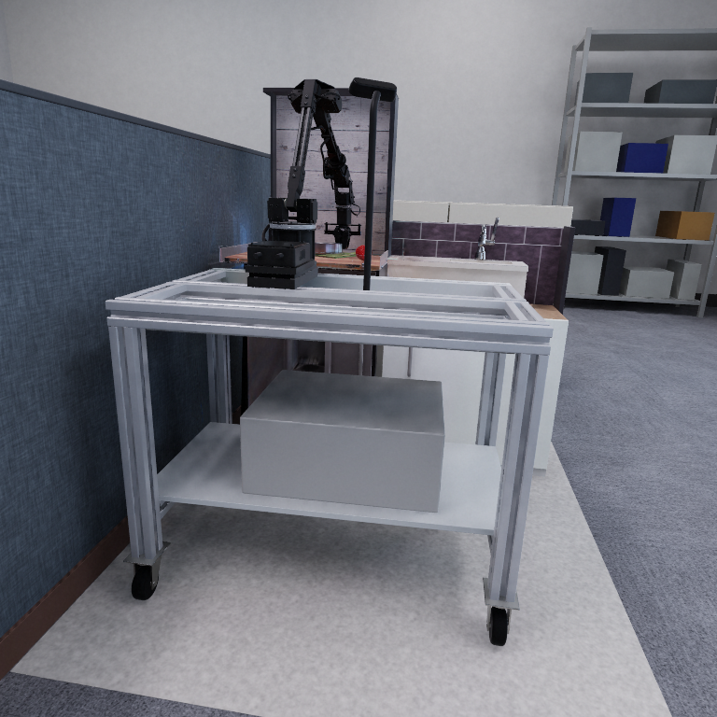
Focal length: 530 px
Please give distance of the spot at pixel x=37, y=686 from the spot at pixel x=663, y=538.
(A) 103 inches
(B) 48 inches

B

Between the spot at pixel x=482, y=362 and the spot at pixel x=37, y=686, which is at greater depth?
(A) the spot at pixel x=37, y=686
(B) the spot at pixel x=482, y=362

B

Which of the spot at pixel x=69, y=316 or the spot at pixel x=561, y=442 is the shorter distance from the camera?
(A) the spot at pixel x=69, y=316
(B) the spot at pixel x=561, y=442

A

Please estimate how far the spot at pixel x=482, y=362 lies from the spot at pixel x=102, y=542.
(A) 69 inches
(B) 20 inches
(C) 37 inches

C

